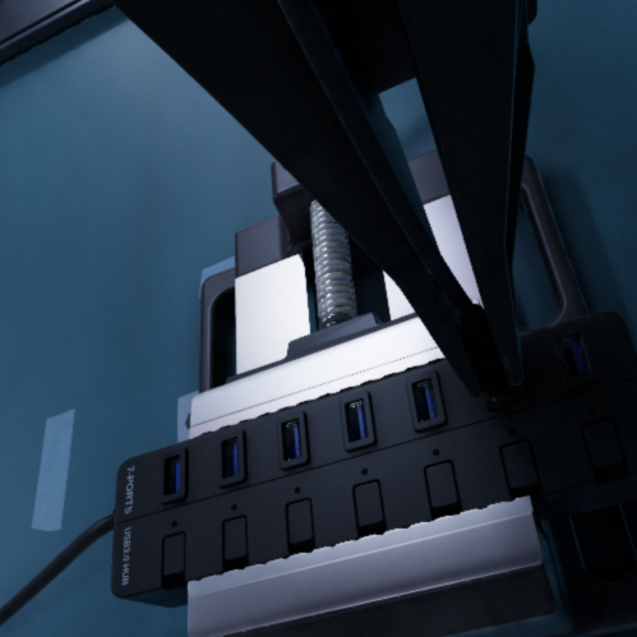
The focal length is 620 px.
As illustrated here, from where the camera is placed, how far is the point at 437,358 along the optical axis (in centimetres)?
17.6

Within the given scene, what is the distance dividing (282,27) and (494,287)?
2.34 inches

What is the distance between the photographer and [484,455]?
0.502 feet

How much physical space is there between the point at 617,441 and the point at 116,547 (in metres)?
0.149

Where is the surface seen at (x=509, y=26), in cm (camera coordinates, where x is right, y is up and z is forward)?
(2.9, 4.1, 9.8)

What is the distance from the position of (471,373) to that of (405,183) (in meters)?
0.044

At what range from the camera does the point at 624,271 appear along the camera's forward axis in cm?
22.6

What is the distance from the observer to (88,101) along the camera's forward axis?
496 millimetres

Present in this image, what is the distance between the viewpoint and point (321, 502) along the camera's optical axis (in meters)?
0.167

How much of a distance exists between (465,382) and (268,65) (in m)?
0.076

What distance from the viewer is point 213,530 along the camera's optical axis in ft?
0.584

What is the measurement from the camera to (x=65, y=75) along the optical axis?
0.534m

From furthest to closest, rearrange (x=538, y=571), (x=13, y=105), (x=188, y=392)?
1. (x=13, y=105)
2. (x=188, y=392)
3. (x=538, y=571)

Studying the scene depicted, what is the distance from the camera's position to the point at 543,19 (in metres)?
0.324

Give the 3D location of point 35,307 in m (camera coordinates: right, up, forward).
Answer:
(-0.159, 0.000, 0.391)

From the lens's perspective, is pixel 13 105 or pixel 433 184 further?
pixel 13 105

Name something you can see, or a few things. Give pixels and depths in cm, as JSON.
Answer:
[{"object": "grey vise", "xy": [418, 618], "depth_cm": 14.2}, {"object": "black usb hub", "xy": [383, 448], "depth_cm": 16.8}]
